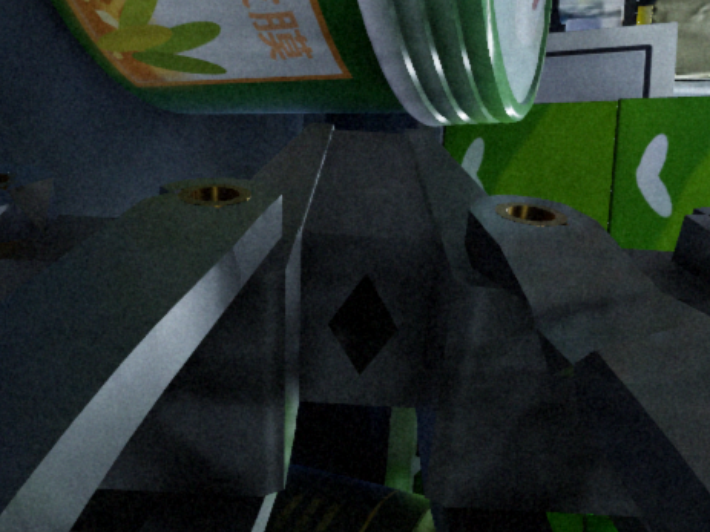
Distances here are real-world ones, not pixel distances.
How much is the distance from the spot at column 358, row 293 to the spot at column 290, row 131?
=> 0.142 m
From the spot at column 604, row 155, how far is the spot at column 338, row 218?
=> 0.233 m
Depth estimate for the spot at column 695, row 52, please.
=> 1.391 m
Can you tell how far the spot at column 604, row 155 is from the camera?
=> 0.256 m
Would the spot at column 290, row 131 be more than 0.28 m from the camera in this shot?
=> No
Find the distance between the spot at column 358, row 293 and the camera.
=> 0.079 m
